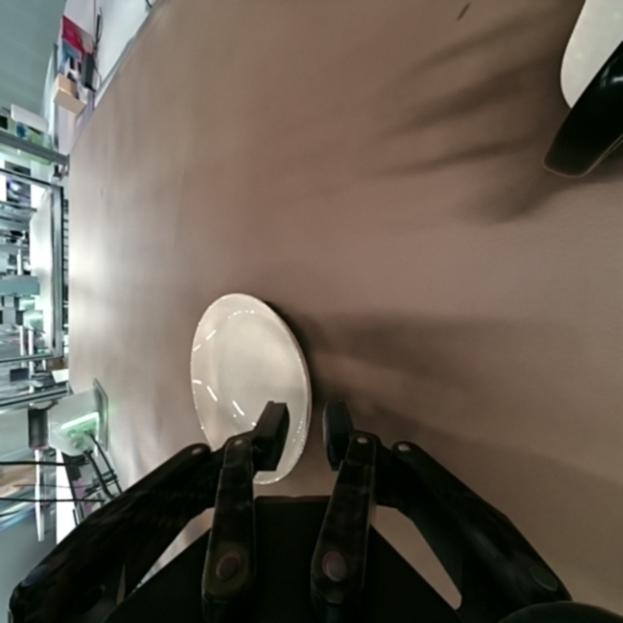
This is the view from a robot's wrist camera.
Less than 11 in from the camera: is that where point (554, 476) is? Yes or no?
Yes.
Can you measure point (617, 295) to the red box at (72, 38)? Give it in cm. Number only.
144.1
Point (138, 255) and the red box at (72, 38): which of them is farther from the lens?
red box at (72, 38)
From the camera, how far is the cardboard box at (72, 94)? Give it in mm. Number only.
777
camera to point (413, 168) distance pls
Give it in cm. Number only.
15.0
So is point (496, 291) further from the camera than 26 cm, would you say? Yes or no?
No.
